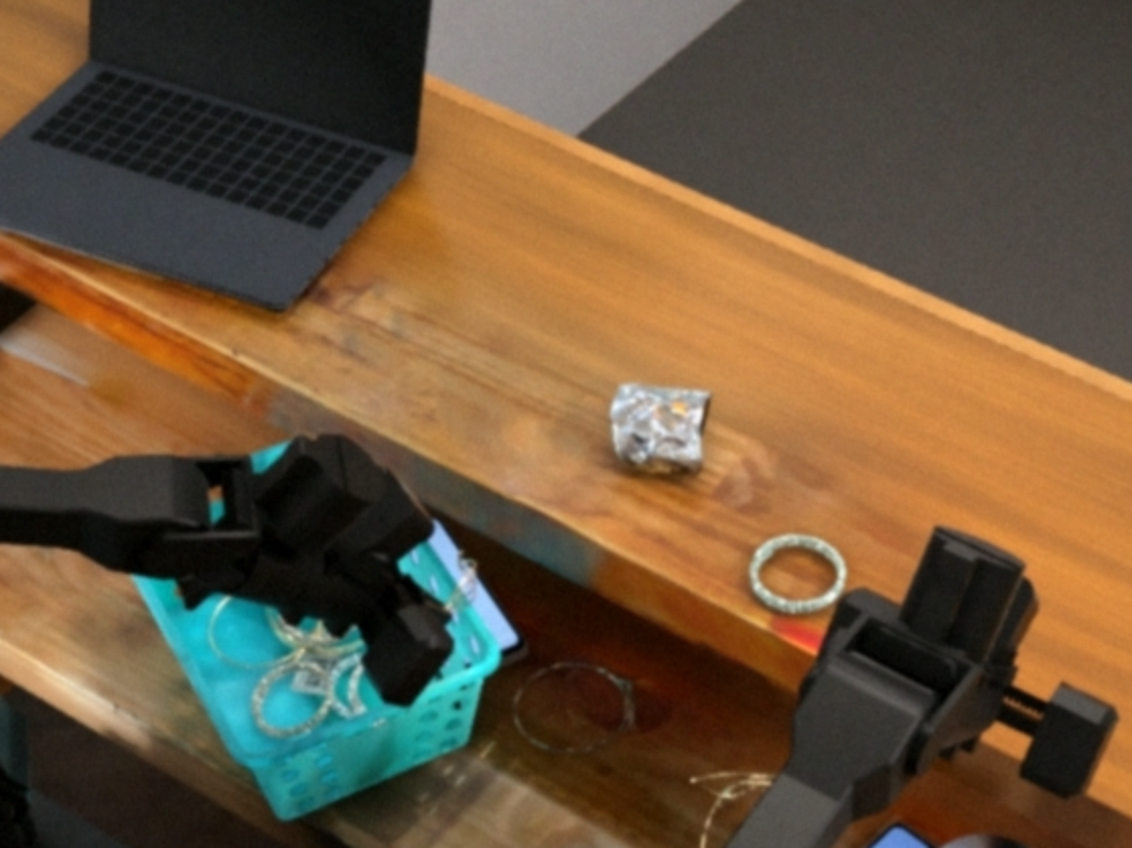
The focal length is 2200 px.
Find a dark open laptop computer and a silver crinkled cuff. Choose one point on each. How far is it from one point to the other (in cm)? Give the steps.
Dark open laptop computer: pixel (228, 63), depth ≈ 187.6 cm
Silver crinkled cuff: pixel (672, 420), depth ≈ 160.7 cm
Offset in the image plane ≈ 51.0 cm
Depth offset = 187.6 − 160.7 = 26.9 cm
Distance = √(offset in the image plane² + depth offset²) = √(51.0² + 26.9²) = 57.7 cm
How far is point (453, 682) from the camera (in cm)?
162.0
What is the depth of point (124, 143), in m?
1.844
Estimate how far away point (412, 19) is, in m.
1.802
